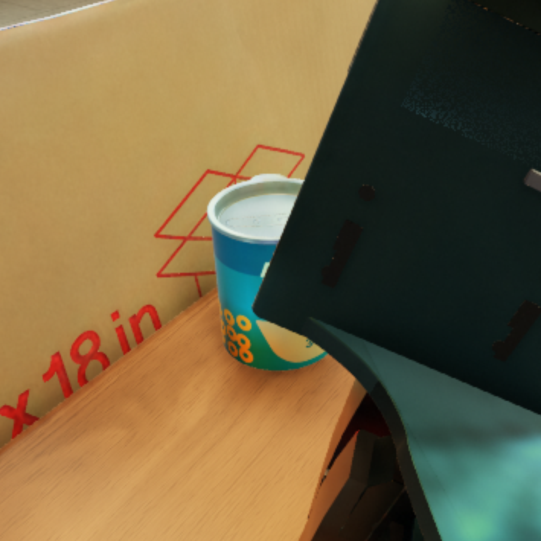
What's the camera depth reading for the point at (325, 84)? around 54.1 centimeters
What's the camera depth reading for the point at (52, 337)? around 38.1 centimeters
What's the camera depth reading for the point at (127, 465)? around 34.1 centimeters
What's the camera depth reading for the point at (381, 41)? around 8.0 centimeters
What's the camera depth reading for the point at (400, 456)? around 8.9 centimeters
